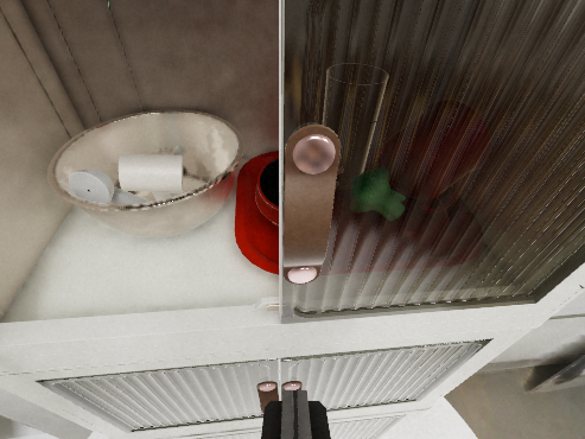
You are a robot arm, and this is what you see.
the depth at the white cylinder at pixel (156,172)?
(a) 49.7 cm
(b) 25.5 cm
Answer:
(b) 25.5 cm
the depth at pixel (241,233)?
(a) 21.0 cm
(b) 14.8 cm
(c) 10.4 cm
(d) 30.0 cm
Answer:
(d) 30.0 cm
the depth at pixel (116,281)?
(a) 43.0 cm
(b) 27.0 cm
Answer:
(b) 27.0 cm
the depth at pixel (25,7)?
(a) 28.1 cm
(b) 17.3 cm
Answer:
(a) 28.1 cm
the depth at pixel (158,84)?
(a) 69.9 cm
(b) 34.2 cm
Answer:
(b) 34.2 cm
